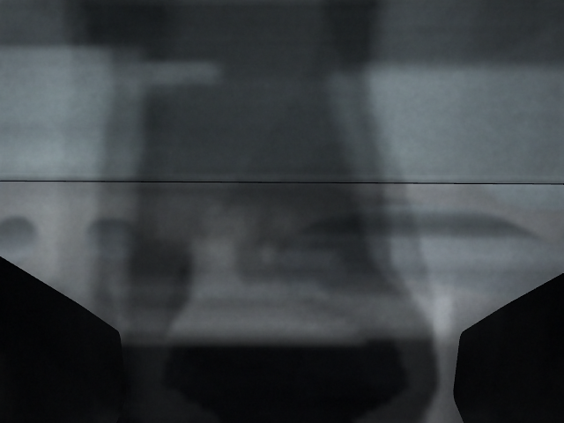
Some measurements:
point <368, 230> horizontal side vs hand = right
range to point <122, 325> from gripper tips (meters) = 0.030
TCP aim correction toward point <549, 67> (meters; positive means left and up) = -0.044, +0.040
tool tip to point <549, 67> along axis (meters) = 0.026
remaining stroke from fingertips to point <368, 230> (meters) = 0.015
